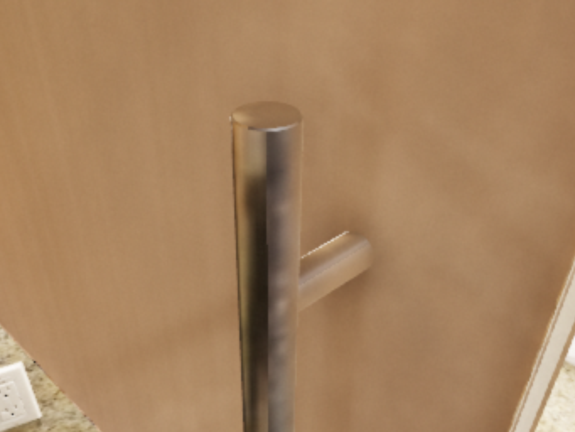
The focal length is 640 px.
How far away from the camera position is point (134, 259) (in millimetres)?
229

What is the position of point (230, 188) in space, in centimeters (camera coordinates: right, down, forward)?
(-1.5, -0.6, 16.8)

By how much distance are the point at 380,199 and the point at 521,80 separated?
1.48 inches

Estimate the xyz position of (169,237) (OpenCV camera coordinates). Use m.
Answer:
(-0.038, 0.007, 0.203)

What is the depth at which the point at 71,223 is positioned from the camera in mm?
260

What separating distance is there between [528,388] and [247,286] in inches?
2.25

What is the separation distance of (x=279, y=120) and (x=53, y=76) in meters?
0.145

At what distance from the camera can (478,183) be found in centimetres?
11.3

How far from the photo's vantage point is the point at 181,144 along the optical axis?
17.8 cm

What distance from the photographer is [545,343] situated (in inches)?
4.46

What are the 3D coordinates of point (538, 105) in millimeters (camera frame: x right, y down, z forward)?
(37, -16, 101)

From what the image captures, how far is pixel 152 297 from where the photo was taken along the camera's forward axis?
0.230 meters

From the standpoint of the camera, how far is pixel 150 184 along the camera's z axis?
0.199m

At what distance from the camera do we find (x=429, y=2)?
10.9 centimetres

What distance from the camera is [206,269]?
193mm
